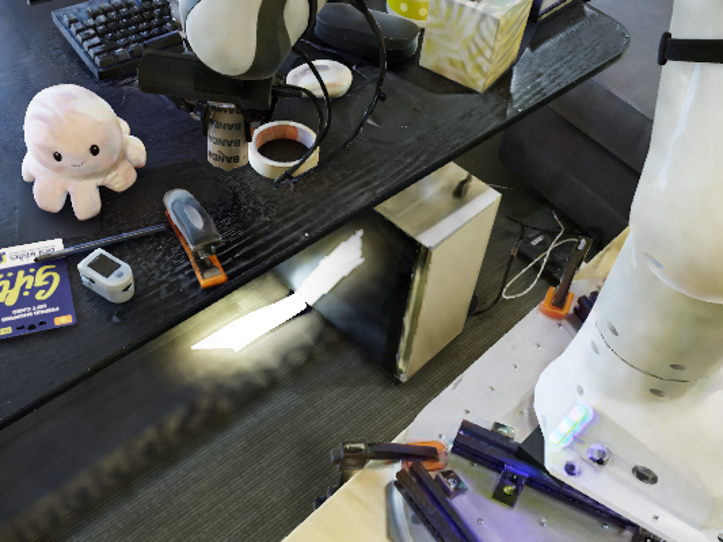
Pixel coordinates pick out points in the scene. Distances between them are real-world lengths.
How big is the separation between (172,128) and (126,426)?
74.4cm

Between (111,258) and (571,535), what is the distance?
0.559m

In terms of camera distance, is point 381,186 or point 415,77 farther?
point 415,77

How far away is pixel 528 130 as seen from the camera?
79.12 inches

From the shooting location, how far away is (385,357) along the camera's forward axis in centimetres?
166.8

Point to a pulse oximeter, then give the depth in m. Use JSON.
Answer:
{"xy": [96, 270], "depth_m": 0.867}

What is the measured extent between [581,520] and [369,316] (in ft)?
3.047

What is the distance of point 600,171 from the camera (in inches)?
73.84

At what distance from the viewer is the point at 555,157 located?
6.477 ft

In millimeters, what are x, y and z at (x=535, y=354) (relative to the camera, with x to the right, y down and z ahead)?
(185, 89, 845)

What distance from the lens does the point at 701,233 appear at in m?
0.431

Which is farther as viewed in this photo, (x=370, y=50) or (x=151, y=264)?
(x=370, y=50)

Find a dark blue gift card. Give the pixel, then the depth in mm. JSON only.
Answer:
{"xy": [14, 306], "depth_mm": 863}

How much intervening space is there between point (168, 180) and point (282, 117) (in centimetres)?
20.1

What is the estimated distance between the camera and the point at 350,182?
1047 mm

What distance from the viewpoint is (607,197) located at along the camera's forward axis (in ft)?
6.211

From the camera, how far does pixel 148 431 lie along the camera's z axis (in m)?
1.579

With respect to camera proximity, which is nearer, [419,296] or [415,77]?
[415,77]

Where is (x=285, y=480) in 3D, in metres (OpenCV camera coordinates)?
(-0.149, 0.410, 1.538)
